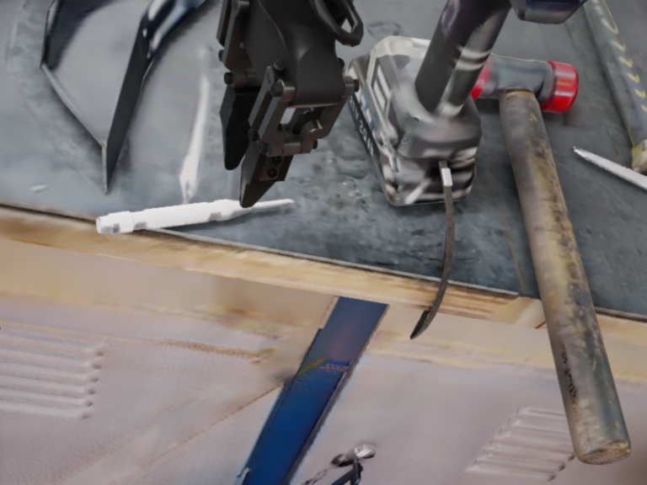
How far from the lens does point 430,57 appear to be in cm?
68.5

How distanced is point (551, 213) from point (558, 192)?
0.022 m

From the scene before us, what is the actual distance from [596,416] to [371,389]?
0.979ft

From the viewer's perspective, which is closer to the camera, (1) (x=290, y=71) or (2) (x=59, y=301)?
(1) (x=290, y=71)

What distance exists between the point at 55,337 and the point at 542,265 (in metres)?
0.380

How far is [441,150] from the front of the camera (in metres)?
0.711

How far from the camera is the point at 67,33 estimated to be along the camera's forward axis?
71.4 cm

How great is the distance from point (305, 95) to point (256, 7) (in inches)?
2.45

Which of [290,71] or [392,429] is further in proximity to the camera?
[392,429]

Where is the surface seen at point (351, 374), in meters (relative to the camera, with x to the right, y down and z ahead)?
(0.023, 0.108, 0.907)

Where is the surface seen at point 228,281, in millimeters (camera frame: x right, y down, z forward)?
(-69, 29, 811)

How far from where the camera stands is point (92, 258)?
0.786 m

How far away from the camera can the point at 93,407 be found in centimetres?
94.7

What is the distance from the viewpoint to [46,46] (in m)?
0.706

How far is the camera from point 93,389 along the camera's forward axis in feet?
3.028

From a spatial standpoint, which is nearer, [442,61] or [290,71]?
[290,71]

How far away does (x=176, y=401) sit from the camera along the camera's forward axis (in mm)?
941
